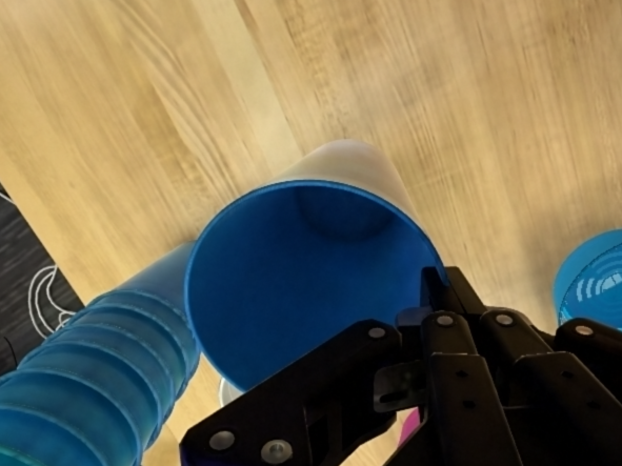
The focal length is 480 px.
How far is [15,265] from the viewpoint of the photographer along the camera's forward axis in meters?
1.559

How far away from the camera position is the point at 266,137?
1.186 feet

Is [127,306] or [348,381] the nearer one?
[348,381]

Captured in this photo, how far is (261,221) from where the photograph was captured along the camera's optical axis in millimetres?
230

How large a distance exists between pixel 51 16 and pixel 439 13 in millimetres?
265

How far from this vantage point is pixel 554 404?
8.3cm

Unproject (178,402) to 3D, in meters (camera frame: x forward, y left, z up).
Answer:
(0.457, 0.125, -0.162)

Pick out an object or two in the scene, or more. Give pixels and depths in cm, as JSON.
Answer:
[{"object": "blue cup", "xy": [73, 410], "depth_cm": 19.8}]

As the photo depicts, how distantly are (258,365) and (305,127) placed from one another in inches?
8.47

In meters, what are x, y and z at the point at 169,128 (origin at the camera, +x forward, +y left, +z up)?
(0.370, 0.103, 0.076)

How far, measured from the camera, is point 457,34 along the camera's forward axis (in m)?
0.321

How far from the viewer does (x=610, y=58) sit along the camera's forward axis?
0.312 m

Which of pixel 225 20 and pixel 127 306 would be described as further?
pixel 225 20

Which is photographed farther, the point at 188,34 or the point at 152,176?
the point at 152,176

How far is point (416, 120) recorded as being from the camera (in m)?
0.343

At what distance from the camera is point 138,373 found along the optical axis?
236mm

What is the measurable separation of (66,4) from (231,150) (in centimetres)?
14.3

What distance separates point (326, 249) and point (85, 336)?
134 mm
